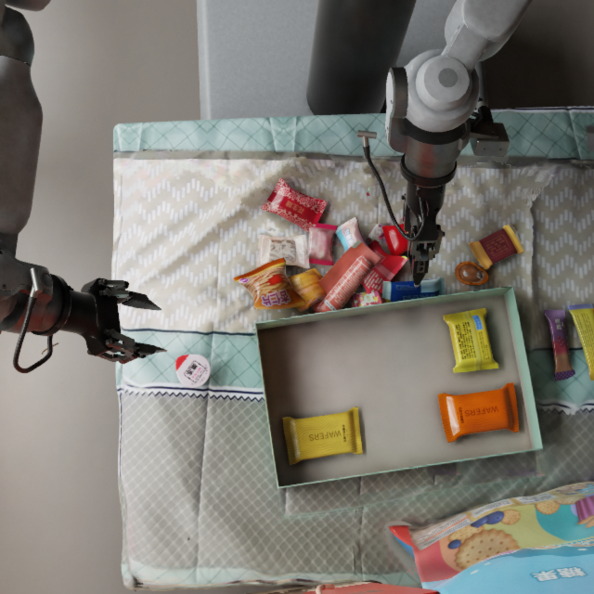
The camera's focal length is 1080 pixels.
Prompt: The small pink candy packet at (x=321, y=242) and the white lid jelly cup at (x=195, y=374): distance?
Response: 0.26 meters.

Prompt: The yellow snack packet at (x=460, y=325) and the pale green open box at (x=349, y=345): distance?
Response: 0.16 meters.

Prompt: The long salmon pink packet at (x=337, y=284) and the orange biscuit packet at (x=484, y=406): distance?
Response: 0.26 meters.

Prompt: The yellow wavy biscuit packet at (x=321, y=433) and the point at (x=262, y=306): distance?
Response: 0.19 meters.

